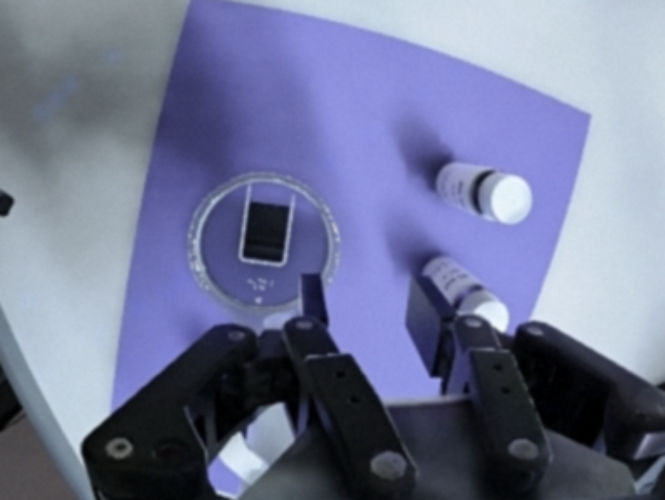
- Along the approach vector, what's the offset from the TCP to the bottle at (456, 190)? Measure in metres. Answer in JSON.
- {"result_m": 0.059}
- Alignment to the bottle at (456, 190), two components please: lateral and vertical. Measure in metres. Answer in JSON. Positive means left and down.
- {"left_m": -0.057, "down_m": -0.030}
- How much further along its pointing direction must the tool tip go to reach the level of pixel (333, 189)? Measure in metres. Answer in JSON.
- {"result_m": 0.100}
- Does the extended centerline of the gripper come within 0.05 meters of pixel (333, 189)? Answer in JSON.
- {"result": true}
